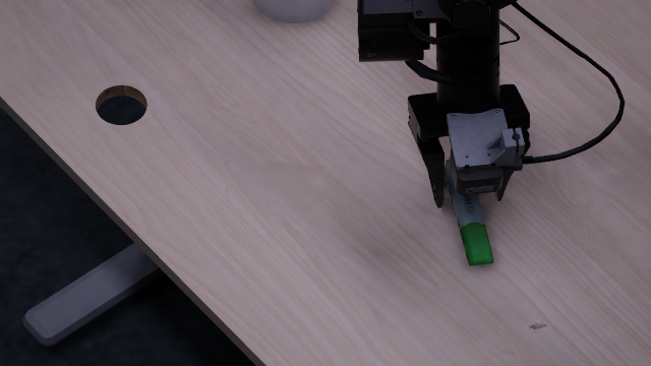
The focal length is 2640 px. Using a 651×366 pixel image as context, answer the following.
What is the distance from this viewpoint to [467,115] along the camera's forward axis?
237.4cm

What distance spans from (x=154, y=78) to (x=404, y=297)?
345 millimetres

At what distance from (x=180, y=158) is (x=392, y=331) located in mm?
275

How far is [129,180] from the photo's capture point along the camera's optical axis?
2.470m

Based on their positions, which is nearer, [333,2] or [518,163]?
[518,163]

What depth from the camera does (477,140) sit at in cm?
234.6

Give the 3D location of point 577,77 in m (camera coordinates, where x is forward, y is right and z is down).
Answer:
(2.572, 0.245, -0.102)

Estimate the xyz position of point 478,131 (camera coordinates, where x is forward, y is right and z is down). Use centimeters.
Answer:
(235.2, 13.6, -4.6)

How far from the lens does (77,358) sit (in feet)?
10.091

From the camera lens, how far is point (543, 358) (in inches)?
93.27

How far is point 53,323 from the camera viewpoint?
3060 millimetres

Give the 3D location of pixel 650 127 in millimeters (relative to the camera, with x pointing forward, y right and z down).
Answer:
(2538, 312, -53)

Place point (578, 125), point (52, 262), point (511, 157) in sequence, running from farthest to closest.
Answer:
point (52, 262), point (578, 125), point (511, 157)

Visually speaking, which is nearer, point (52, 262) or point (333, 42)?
point (333, 42)

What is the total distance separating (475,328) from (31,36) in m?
0.538

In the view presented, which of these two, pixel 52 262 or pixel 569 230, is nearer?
pixel 569 230

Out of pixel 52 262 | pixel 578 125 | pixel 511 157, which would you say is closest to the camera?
pixel 511 157

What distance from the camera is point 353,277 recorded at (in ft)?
7.921

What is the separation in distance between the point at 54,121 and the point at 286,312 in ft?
1.012

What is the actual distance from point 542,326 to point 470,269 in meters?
0.088

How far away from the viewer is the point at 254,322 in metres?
2.378

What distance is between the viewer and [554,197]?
2.481 metres

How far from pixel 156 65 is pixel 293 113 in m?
0.144
